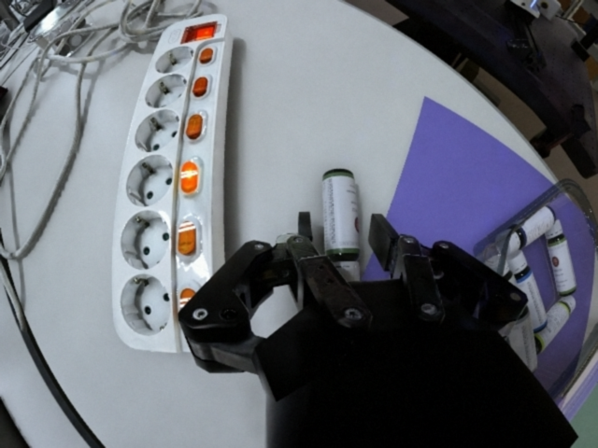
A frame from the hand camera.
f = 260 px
(1) how far away is the surface at (x=412, y=94) from the camera in this shot
Use m.
Solution: It's 0.229 m away.
(2) How far does the surface at (x=252, y=70) lie from the point of view of this shot in m?
Solution: Approximately 0.231 m.
(3) For the log: distance between the yellow-green banded bottle @ (x=561, y=314) and the white power strip @ (x=175, y=122) in m?
Solution: 0.394 m or so.
